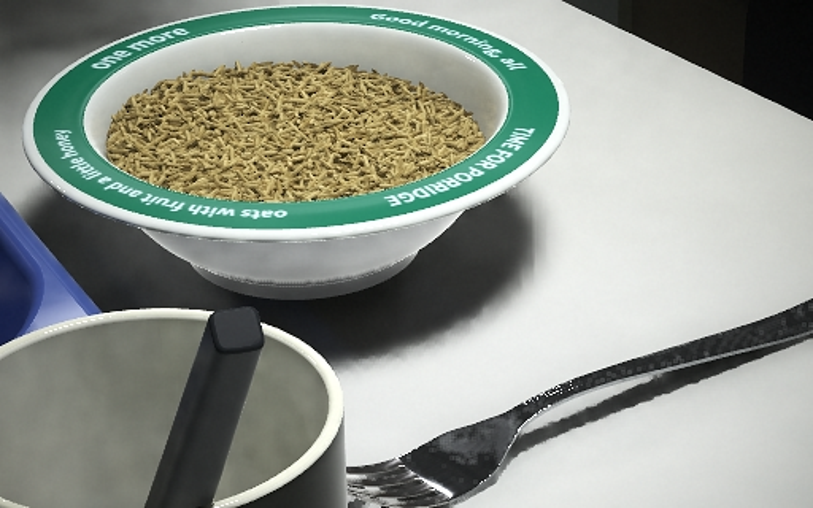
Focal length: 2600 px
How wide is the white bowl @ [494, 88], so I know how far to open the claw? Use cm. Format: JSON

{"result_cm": 15.7}

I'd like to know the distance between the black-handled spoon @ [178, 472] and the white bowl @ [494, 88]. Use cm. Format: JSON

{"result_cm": 32.2}

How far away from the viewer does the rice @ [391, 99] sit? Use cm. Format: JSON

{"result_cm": 83.2}

